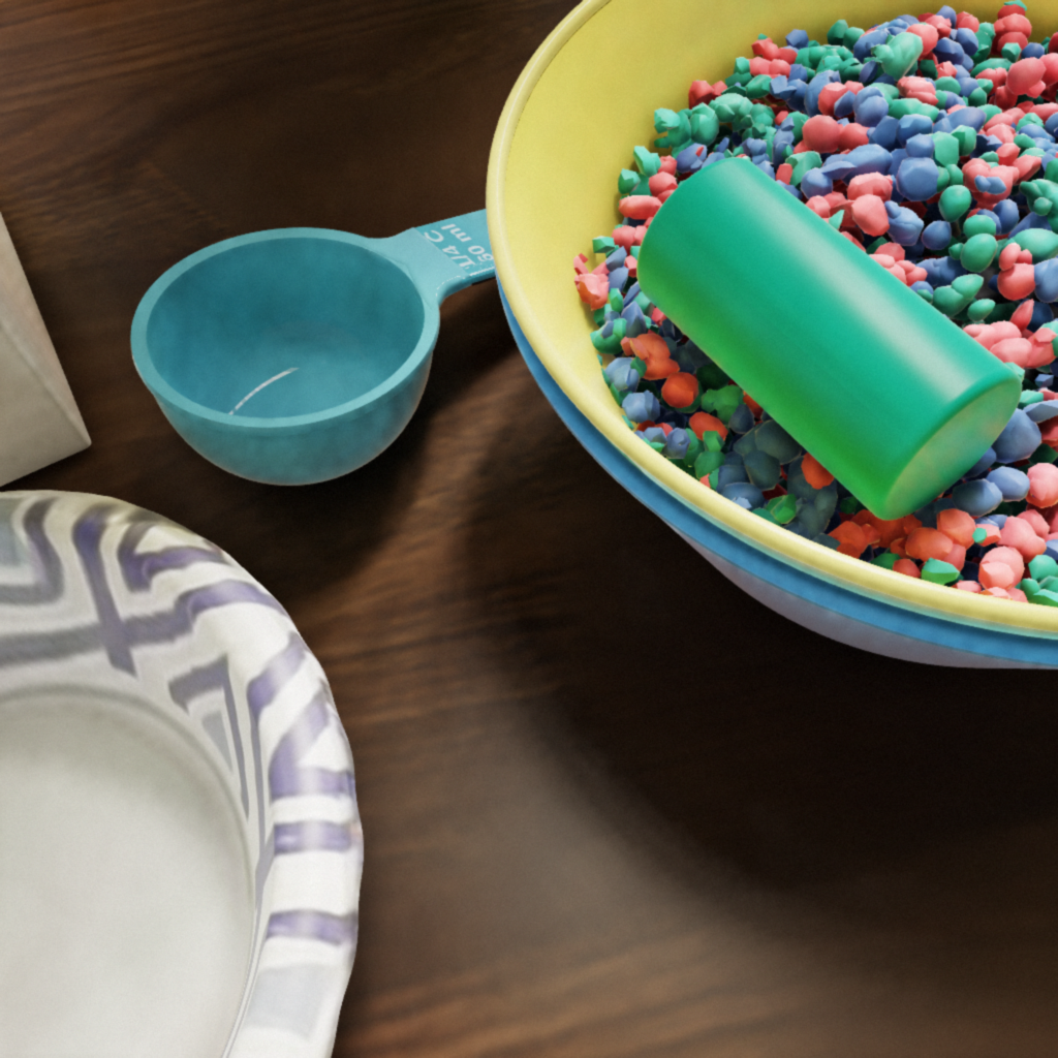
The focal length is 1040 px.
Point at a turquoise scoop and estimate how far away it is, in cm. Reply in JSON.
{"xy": [285, 335], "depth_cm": 24.7}
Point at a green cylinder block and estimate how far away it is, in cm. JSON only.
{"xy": [825, 300], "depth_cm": 15.6}
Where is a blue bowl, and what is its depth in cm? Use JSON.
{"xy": [804, 607], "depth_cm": 15.2}
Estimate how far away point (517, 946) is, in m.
0.181
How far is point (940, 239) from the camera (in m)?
0.186
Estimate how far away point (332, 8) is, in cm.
33.6
